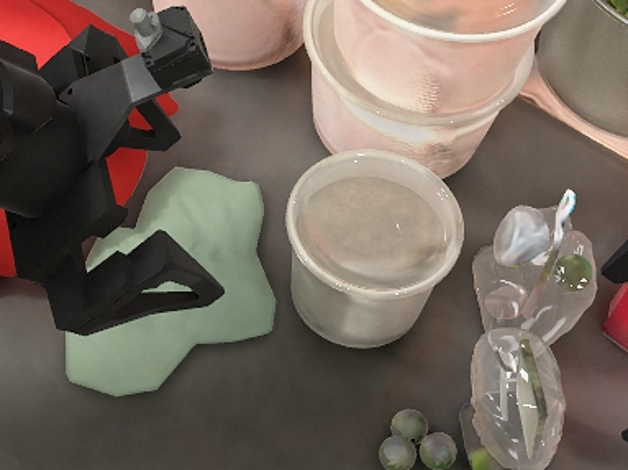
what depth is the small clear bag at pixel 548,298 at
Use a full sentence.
The distance from the camera to the small clear bag at pixel 548,298 is 74.9 centimetres.
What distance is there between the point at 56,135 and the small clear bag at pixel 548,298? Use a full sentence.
The 3D distance between the point at 56,135 and the small clear bag at pixel 548,298 comes to 29.3 centimetres.
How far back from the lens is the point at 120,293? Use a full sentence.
The depth of the point at 120,293 is 62.0 centimetres.
